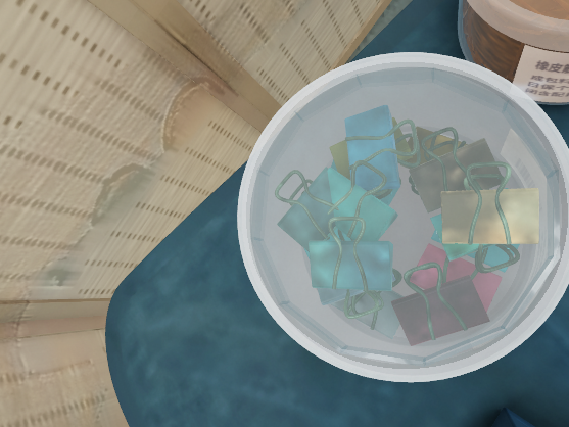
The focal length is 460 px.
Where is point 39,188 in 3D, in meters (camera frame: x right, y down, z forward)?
(-0.325, -0.033, 0.588)

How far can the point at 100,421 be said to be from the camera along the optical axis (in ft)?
2.46

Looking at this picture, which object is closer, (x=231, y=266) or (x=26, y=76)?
(x=231, y=266)

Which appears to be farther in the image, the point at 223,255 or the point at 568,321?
the point at 223,255

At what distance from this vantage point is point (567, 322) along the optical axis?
187mm

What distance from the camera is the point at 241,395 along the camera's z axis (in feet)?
0.74

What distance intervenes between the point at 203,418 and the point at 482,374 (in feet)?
0.43

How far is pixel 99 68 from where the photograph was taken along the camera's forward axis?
55.2cm

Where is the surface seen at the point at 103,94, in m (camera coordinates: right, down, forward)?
(-0.237, -0.156, 0.580)

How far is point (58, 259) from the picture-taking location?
0.70 metres

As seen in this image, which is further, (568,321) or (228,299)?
(228,299)

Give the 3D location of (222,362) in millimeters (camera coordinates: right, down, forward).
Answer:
(-32, 74, 231)

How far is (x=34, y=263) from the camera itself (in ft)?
2.17

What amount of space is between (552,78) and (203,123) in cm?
66.6

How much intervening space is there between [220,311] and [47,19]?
0.41 m

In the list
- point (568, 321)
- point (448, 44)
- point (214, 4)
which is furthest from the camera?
point (214, 4)

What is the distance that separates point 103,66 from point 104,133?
100mm

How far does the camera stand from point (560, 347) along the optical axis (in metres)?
0.19

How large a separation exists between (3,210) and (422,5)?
0.55 metres

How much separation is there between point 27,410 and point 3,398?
0.04 meters

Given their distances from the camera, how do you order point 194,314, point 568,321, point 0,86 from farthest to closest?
point 0,86, point 194,314, point 568,321

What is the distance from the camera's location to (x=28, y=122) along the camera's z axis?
20.40 inches

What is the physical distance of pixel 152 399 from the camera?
24.1 centimetres
